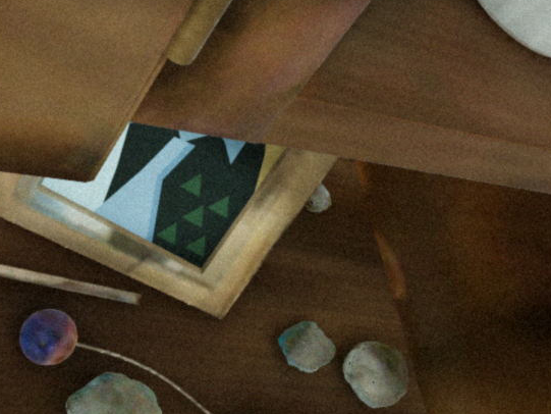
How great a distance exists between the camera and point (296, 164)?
0.533m

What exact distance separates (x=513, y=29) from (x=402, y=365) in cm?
39.4

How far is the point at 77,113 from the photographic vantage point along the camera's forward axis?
6.34 inches

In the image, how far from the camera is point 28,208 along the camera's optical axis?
1.814 ft

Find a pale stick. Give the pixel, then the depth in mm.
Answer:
(49, 280), 546 mm

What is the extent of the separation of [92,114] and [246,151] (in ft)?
1.225

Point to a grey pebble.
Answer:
(297, 347)

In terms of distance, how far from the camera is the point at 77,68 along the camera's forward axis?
0.496ft

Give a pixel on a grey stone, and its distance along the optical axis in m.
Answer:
[379, 368], 0.605 m

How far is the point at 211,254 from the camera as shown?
57.5 centimetres

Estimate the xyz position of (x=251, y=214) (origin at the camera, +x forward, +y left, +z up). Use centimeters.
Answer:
(55.3, 1.5, -0.5)

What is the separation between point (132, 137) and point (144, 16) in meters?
0.393

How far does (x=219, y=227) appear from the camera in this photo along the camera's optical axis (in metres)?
0.564

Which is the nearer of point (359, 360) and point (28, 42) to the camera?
point (28, 42)

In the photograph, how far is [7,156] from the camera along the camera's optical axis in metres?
0.167

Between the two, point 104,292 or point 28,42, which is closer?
point 28,42

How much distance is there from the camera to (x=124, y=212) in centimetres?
56.0

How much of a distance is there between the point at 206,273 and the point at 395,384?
15.1cm

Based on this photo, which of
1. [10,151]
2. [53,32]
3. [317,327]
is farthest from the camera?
[317,327]

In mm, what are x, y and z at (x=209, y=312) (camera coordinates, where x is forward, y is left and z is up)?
(593, 44, -70)
